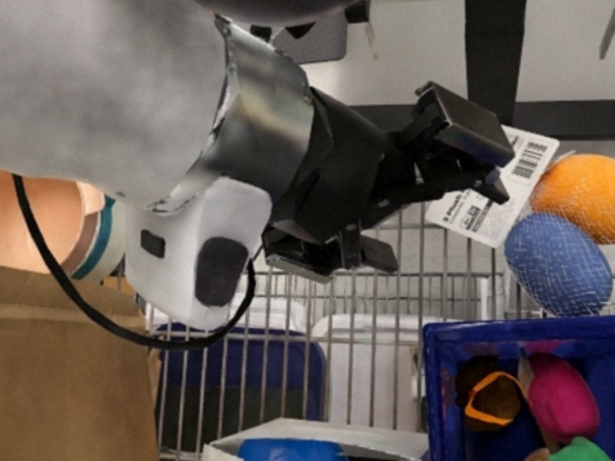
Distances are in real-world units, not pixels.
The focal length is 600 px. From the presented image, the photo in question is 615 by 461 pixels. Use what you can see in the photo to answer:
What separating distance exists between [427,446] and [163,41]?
1.078 ft

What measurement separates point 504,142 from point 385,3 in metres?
1.20

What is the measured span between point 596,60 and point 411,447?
3.674ft

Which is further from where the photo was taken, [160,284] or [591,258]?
[591,258]

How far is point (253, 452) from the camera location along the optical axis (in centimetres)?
37.2

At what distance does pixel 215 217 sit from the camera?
0.24m

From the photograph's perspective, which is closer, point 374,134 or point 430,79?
point 374,134

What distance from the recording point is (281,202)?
273 millimetres

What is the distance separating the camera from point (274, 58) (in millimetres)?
253

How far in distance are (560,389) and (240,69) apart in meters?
0.29

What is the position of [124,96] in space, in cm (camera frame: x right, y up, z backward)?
(-6.1, 4.4, -20.2)

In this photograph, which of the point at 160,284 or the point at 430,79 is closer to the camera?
the point at 160,284

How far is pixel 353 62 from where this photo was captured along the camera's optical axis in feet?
4.60

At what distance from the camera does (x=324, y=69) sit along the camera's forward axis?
1420 millimetres

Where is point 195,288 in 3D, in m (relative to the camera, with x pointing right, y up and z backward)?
(-0.046, -0.024, -0.249)

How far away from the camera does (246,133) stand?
0.766ft

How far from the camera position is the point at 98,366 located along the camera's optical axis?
0.50 m
